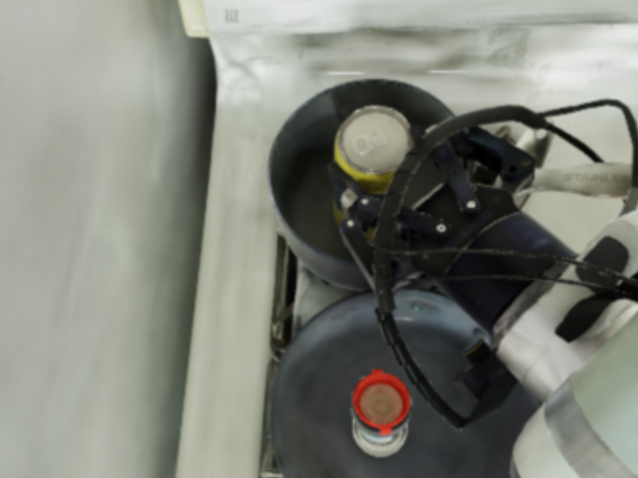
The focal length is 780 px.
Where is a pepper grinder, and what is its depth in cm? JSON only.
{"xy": [389, 411], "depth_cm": 54.2}
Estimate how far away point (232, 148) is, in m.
0.778
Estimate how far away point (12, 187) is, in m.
0.430
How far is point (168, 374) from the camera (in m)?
0.762
